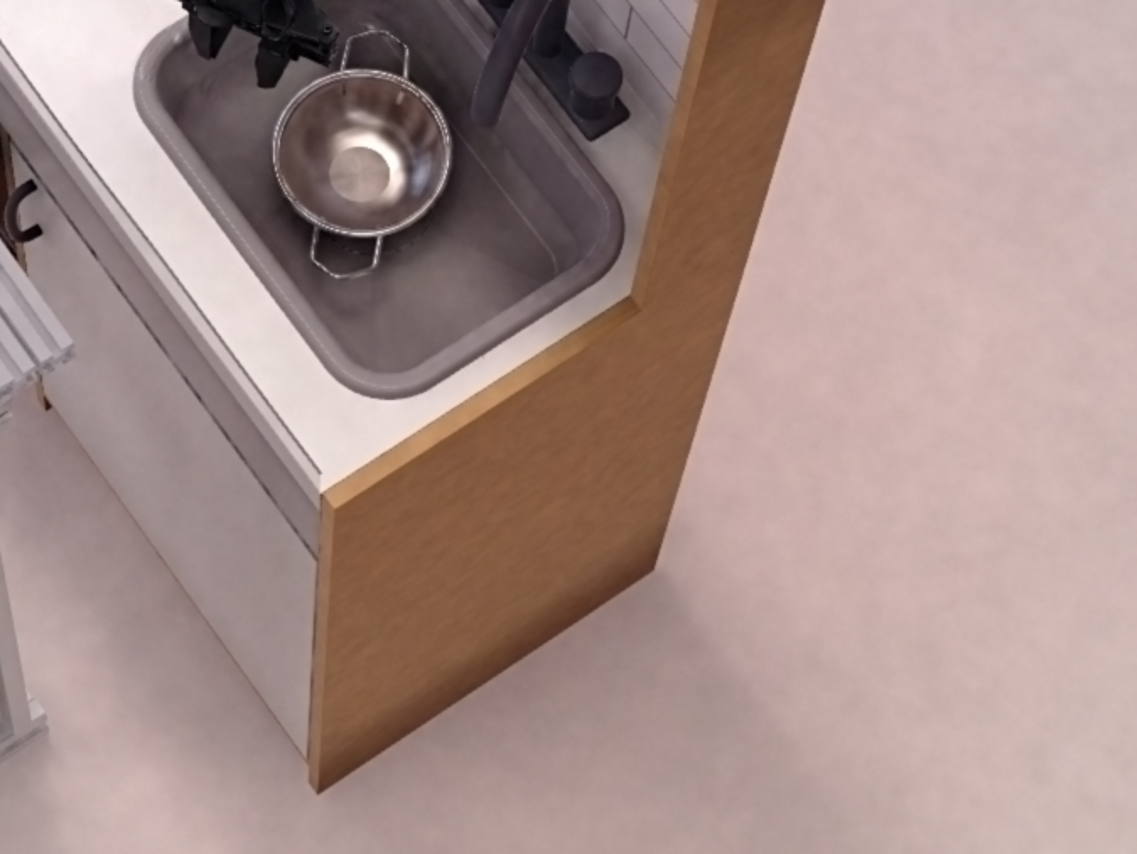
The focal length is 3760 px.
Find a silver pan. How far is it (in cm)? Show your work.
Pixel: (383, 169)
Edges: (295, 95), (425, 214)
Span in pixels = √((425 - 295)² + (214 - 95)²) = 176 px
True span ≈ 9.8 cm
Depth = focal length · true span / span in pixels = 3760 · 9.8 / 176 = 209.4 cm
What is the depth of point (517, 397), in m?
1.945
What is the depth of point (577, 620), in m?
2.447
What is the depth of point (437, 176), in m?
2.017
